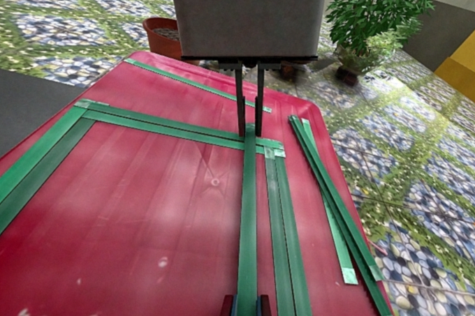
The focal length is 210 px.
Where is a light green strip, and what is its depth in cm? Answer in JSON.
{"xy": [339, 238], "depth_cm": 24.5}
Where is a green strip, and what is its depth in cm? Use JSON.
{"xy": [247, 276], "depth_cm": 17.0}
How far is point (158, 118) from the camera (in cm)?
29.2
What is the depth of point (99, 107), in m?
0.27
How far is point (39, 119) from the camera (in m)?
0.44
